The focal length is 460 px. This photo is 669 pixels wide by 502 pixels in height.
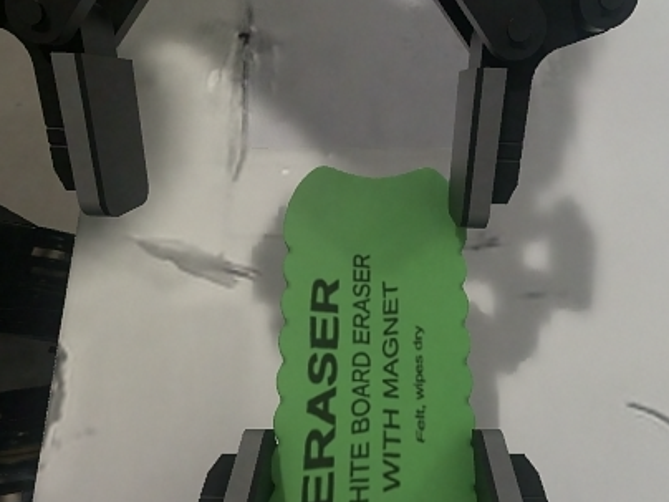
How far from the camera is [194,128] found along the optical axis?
0.25m

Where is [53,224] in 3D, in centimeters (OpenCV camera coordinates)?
(-61.8, -5.9, 108.1)

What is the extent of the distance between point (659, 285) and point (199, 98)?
256 mm

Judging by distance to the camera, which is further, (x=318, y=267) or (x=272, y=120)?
(x=272, y=120)

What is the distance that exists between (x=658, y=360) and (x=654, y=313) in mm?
22

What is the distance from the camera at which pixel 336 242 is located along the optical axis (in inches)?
5.19

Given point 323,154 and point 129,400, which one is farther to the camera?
point 323,154

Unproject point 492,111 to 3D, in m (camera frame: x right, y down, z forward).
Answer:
(0.036, -0.031, 0.099)

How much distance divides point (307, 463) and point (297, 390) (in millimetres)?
18

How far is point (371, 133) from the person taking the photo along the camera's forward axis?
0.804 ft

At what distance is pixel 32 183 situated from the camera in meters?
1.12

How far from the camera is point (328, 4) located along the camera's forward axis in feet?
0.91

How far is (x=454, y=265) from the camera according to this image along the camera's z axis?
127 millimetres

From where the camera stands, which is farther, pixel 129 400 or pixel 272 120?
pixel 272 120

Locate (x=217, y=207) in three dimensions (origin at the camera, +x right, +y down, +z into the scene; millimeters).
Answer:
(-57, -22, 237)

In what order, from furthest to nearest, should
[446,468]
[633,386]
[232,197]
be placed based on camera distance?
[232,197] → [633,386] → [446,468]

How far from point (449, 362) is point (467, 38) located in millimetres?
83

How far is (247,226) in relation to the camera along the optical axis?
0.23 m

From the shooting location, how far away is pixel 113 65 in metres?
0.12

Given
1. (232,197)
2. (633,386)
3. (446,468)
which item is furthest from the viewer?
(232,197)

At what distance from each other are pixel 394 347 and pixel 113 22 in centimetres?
10.9

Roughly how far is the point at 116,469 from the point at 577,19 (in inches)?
8.88

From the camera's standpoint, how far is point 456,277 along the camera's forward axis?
12.6 centimetres
